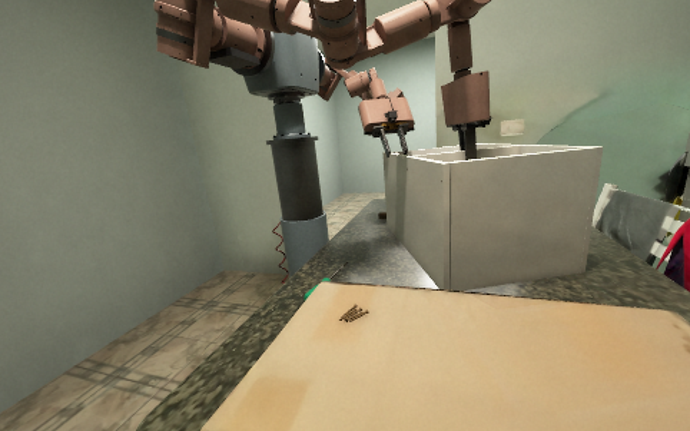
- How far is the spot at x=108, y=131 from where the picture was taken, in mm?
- ~1767 mm.
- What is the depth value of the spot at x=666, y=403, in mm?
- ~222 mm.
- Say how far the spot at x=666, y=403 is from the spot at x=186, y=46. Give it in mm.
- ~861 mm.
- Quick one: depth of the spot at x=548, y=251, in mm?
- ~539 mm.
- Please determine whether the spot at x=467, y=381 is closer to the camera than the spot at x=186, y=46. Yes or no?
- Yes.
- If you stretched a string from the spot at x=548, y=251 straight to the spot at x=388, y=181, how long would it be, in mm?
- ~460 mm.
